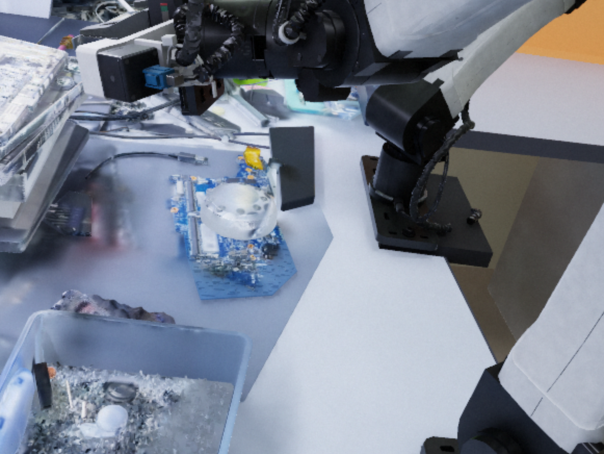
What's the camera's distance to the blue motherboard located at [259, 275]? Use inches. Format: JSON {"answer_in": 23.8}
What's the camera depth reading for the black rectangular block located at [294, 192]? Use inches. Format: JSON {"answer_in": 29.1}
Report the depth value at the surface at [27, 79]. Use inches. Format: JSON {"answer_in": 23.3}
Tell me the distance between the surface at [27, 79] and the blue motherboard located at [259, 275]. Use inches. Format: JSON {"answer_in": 11.4}
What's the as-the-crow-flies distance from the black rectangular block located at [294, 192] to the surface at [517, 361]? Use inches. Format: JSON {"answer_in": 18.4}
